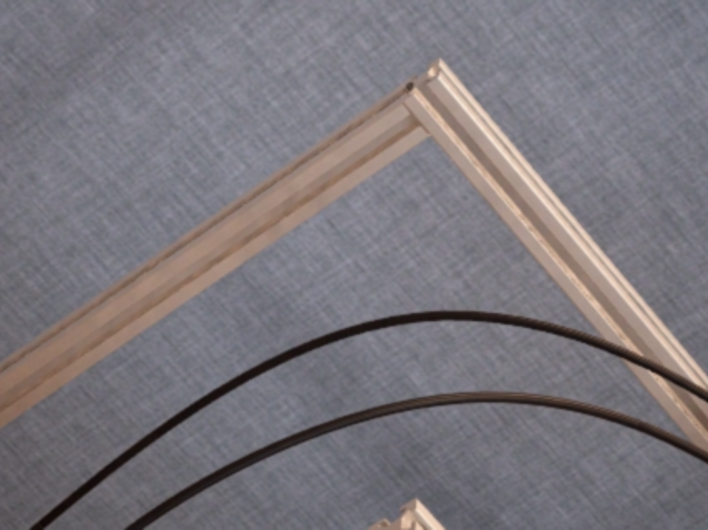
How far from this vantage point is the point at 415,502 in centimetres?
92.4

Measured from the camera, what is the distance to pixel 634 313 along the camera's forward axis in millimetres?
1257

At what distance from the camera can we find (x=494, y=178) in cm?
123.5

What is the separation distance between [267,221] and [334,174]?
0.122 feet

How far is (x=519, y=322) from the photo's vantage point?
1.140 m

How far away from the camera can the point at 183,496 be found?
103.1cm

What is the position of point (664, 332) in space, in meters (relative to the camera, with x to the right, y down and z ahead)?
(0.138, 0.030, 1.276)

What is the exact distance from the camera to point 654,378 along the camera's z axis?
50.09 inches

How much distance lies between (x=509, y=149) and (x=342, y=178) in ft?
0.240

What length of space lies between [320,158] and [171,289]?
0.096m

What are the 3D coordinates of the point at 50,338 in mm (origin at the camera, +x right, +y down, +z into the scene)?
(-136, 33, 1284)

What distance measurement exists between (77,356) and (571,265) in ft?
0.739

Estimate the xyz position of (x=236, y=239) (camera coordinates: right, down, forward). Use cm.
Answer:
(-5.2, -1.1, 125.5)

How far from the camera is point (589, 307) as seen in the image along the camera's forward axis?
1.256 m

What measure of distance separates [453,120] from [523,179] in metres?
0.040

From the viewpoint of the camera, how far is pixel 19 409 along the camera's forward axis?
129.6 centimetres

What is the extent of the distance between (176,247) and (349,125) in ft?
0.321

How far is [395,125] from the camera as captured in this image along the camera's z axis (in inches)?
48.22
